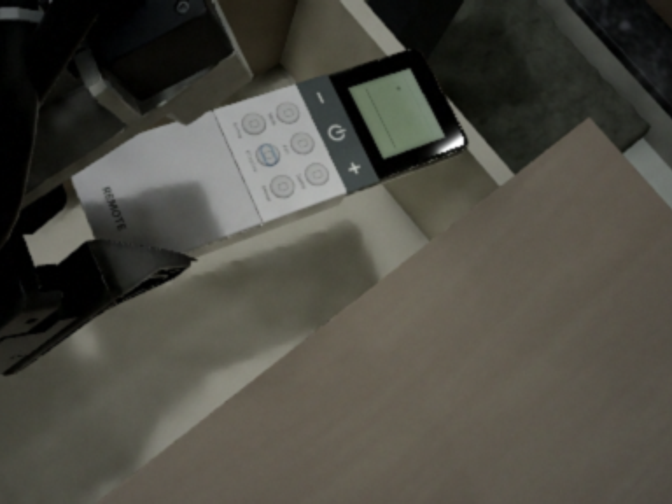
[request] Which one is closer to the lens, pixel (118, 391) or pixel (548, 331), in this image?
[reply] pixel (548, 331)
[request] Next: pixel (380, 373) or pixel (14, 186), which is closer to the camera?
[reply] pixel (14, 186)
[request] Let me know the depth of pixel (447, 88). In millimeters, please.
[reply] 781 millimeters
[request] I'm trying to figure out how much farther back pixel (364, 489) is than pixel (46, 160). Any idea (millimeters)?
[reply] 110 millimeters
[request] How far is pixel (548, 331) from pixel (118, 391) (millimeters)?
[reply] 245 millimeters
